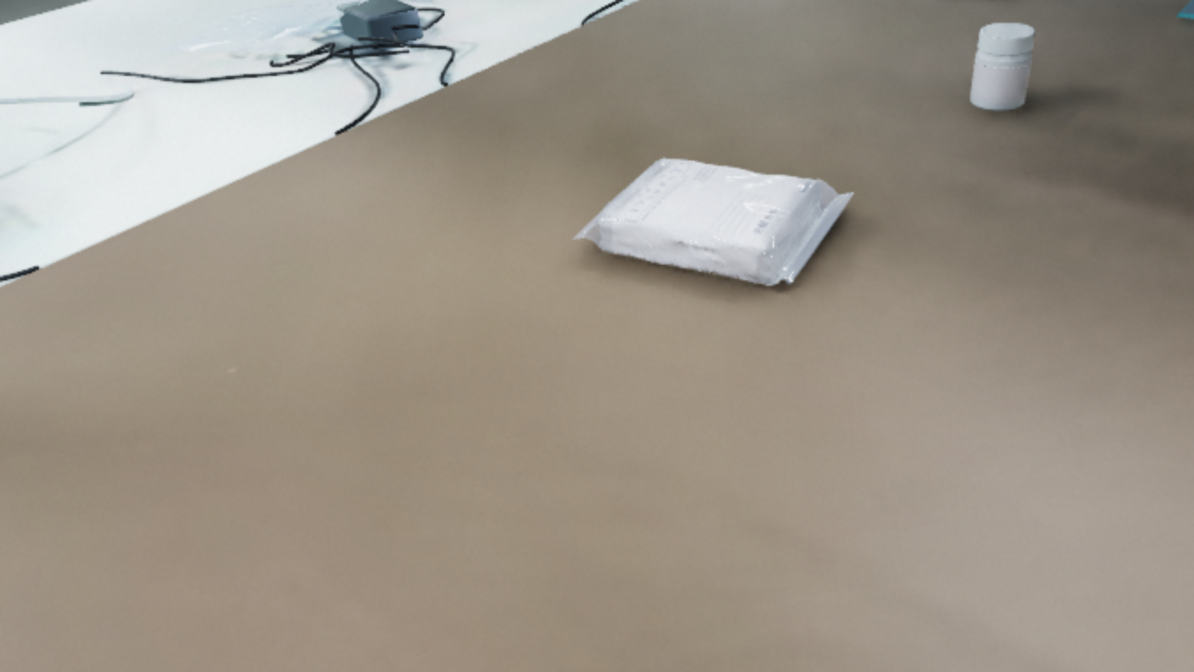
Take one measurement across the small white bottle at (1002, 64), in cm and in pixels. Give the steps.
Actual span ~ 5.6 cm
Edge pixels: (996, 110), (1008, 23)
Span in the image = sqrt((1008 - 996)**2 + (110 - 23)**2) = 88 px
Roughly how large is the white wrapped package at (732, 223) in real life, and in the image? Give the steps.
Actual span ~ 11.0 cm
Edge pixels: (608, 204), (823, 237)
Span in the image = sqrt((823 - 608)**2 + (237 - 204)**2) = 218 px
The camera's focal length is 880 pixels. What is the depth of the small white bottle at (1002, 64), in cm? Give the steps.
Distance = focal length * actual span / span in the image = 880 * 5.6 / 88 = 56.0 cm
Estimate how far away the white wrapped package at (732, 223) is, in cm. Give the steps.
Distance = focal length * actual span / span in the image = 880 * 11.0 / 218 = 44.4 cm
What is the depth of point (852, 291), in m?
0.42
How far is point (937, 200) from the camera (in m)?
0.48
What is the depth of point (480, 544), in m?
0.31
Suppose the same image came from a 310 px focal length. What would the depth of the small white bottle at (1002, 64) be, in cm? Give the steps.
Distance = focal length * actual span / span in the image = 310 * 5.6 / 88 = 19.7 cm
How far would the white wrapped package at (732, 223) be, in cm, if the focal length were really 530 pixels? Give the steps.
Distance = focal length * actual span / span in the image = 530 * 11.0 / 218 = 26.7 cm
